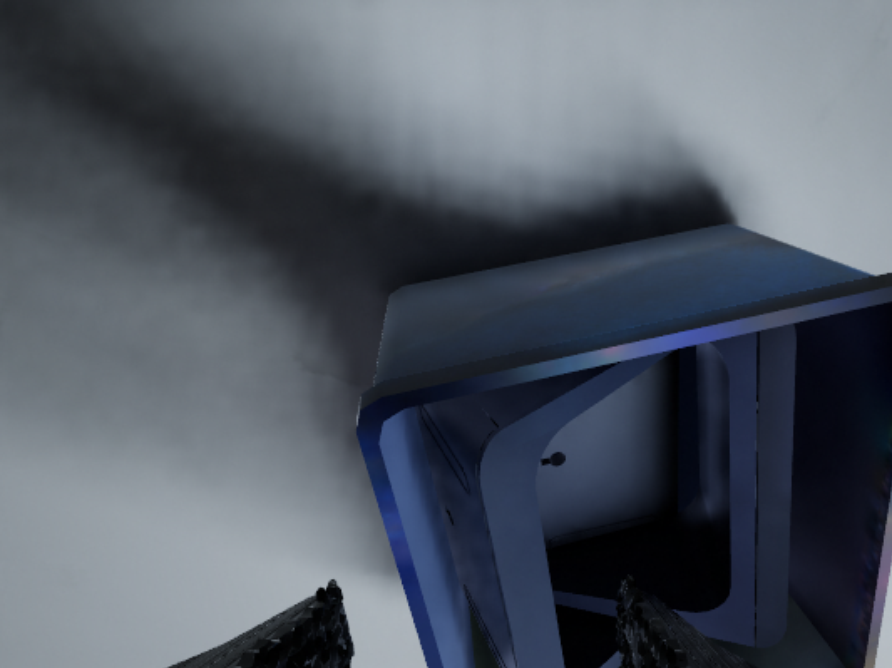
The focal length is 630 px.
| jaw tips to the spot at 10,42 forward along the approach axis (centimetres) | 8.7 |
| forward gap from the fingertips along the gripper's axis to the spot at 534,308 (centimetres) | 8.1 |
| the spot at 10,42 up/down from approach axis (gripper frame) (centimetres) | up by 12.3 |
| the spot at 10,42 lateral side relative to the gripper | left |
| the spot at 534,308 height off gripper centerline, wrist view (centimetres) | up by 4.6 |
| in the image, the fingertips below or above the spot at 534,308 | below |
